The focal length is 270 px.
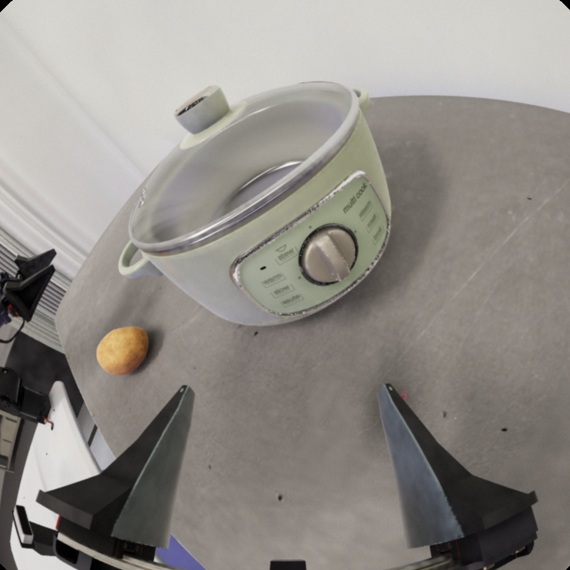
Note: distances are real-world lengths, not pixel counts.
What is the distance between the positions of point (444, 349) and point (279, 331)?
0.509ft

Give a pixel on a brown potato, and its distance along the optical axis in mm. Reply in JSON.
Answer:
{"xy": [126, 355], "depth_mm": 302}

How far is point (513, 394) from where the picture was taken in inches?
5.65

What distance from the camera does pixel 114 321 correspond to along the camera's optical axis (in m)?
0.429

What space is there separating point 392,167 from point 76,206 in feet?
4.568

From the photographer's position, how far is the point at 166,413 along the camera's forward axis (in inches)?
3.77

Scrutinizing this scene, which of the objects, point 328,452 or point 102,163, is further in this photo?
point 102,163

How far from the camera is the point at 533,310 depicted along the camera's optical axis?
16.3 centimetres

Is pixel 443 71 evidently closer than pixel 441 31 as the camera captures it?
No

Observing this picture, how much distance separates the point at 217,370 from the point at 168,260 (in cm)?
14.7

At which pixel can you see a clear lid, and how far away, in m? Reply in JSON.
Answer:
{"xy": [199, 185], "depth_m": 0.162}

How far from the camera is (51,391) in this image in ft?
1.438

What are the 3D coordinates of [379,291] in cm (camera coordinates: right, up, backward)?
(8.8, -0.6, -24.3)

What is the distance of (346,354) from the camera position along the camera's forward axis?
226mm

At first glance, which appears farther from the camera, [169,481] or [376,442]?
[376,442]

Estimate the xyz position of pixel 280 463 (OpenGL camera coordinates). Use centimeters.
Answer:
(-0.4, -15.1, -19.8)

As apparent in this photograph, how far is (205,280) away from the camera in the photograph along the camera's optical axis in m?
0.188

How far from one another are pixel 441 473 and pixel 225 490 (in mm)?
214

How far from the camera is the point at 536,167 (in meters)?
0.217
